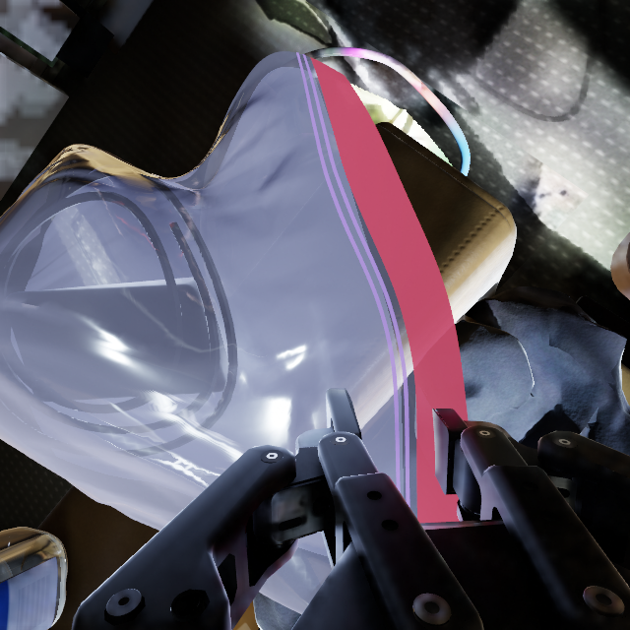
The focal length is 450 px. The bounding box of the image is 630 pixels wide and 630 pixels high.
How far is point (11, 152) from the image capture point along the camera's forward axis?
1.29 m

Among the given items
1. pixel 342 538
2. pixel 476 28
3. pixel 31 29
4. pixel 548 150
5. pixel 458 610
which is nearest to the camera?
pixel 458 610

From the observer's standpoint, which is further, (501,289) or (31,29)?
(31,29)

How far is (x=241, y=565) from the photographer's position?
0.10m

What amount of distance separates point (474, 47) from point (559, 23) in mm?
155

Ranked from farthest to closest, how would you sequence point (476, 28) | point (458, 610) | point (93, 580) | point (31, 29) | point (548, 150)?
point (31, 29) > point (476, 28) > point (548, 150) > point (93, 580) > point (458, 610)

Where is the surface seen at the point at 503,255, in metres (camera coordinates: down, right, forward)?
(-0.036, 0.115, 0.277)

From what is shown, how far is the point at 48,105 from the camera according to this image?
1276 mm

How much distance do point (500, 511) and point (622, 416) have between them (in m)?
0.30

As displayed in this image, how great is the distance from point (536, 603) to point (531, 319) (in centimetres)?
32.0

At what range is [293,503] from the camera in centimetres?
11.1

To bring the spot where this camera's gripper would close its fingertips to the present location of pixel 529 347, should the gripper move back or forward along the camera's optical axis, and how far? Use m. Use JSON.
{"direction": "forward", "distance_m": 0.187}

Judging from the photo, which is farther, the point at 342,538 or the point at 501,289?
the point at 501,289

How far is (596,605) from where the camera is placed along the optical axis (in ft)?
0.21

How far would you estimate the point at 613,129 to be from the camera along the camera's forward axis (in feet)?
2.72

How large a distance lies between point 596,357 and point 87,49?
4.683 ft

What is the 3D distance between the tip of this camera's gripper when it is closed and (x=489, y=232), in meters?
0.13

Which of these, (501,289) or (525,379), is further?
(501,289)

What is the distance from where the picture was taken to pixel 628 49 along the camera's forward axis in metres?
0.83

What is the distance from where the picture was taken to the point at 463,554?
84mm

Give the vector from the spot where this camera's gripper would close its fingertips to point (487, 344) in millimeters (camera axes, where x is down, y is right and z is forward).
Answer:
(-14, 104, 168)

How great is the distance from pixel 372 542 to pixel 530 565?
2.7 cm

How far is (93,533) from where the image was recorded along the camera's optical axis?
11.98 inches

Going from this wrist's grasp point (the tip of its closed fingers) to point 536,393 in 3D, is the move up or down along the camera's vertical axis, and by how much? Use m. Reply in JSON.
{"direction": "down", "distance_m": 0.025}

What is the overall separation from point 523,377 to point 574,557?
27.7 cm

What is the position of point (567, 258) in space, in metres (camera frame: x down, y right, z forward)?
(-0.105, 0.470, 0.842)

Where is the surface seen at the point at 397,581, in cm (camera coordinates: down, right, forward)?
(4.1, 1.3, 6.9)
